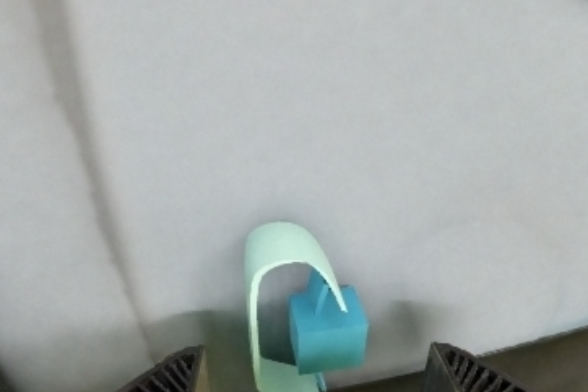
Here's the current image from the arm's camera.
<question>What movement along the gripper's own three axes takes its tips to pixel (546, 259) (meters)? Tell me briefly.</question>
<answer>That's 0.088 m to the right, 0.019 m up and 0.037 m forward.</answer>
<question>How far past the fingertips, in the pointing direction, is pixel (47, 218) (meters)? Tell me briefly.</question>
<answer>Close to 0.008 m.</answer>
<question>In the wrist-mounted camera's picture, how far above or below the tool's aim does pixel (47, 218) appear (meters)? Tell me briefly.</question>
<answer>Pixel (47, 218) is 0.042 m up.</answer>
<question>Determine the left-right offset of pixel (47, 218) from the fingertips. Measure in meters. Tell me briefly.</question>
<answer>That's 0.072 m to the left.</answer>
